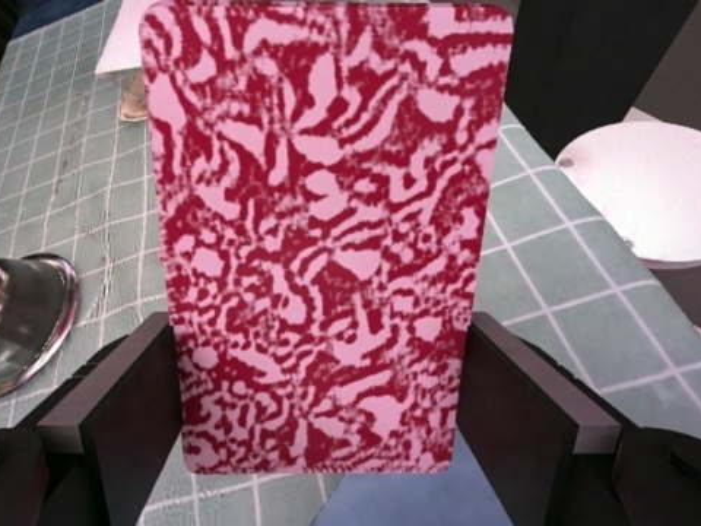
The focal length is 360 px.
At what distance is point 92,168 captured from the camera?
0.356 meters

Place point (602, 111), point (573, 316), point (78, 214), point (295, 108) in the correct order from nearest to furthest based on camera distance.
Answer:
point (295, 108), point (573, 316), point (78, 214), point (602, 111)

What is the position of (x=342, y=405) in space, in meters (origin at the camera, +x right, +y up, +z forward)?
(-0.002, -0.029, 0.074)

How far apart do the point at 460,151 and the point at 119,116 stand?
1.492 feet

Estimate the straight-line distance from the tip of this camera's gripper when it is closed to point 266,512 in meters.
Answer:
0.172

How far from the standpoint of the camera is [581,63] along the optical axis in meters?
0.519

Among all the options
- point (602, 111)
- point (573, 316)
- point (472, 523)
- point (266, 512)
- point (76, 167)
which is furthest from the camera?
point (602, 111)

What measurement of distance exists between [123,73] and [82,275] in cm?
20.5

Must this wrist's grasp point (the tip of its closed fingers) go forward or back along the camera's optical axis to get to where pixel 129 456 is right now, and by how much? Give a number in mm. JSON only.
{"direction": "back", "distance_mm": 30}

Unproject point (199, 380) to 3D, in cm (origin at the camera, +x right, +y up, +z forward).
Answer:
(-3.0, -2.3, 6.8)

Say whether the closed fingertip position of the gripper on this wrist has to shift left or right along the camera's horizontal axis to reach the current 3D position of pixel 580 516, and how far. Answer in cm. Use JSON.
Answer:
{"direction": "right", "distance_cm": 3.4}

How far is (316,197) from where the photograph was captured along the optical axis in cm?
6.2

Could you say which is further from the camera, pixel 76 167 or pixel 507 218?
pixel 76 167

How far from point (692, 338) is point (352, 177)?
239 millimetres

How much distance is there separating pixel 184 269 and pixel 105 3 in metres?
0.721

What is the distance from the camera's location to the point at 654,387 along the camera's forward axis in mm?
199

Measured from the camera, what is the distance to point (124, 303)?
0.892ft

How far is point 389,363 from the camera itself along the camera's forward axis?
7.2 centimetres

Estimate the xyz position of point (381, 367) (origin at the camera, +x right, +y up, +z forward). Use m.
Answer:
(0.006, -0.021, 0.073)

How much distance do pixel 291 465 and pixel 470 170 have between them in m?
0.069

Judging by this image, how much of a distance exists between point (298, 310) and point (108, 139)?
1.422 feet

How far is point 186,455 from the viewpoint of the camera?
7.2 centimetres

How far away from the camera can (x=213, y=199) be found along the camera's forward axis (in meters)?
0.060

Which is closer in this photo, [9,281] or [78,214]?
[9,281]

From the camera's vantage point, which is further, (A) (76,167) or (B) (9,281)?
(A) (76,167)

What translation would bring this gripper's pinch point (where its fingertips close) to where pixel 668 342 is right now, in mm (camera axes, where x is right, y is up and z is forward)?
(170, -21, 131)

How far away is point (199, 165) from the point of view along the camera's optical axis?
5.8 cm
